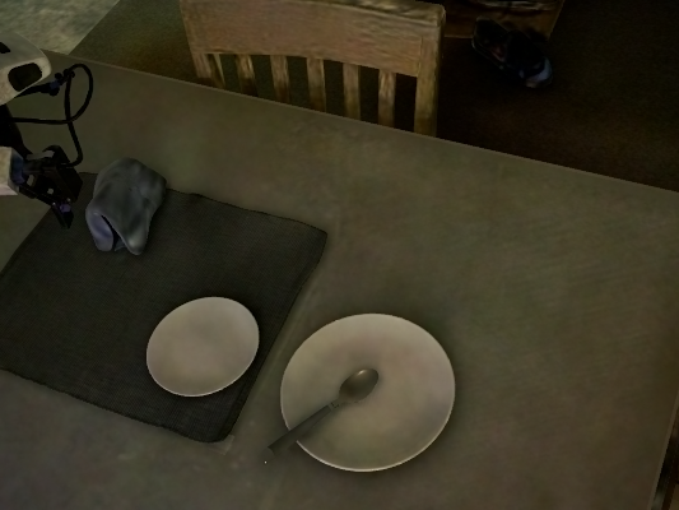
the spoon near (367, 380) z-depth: 911 millimetres
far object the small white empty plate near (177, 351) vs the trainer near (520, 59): The trainer
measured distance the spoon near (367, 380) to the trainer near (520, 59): 1604 millimetres
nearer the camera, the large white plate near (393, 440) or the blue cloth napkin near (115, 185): The large white plate
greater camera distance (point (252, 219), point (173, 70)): Point (173, 70)
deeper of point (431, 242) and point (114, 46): Point (114, 46)
